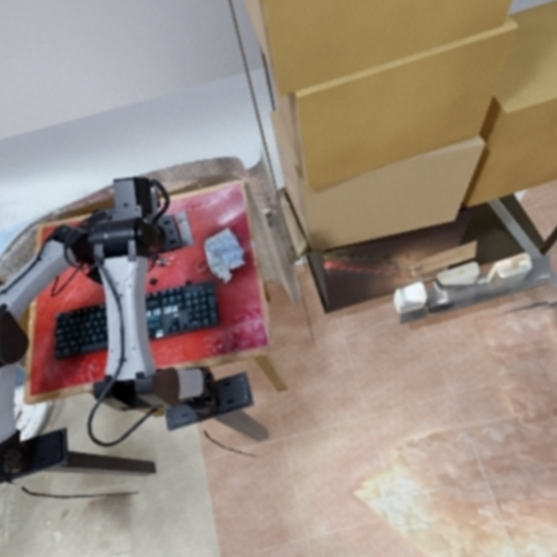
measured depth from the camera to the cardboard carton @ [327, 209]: 111.9 centimeters
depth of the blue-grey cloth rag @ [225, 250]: 123.3 centimeters
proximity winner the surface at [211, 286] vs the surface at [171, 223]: the surface at [171, 223]
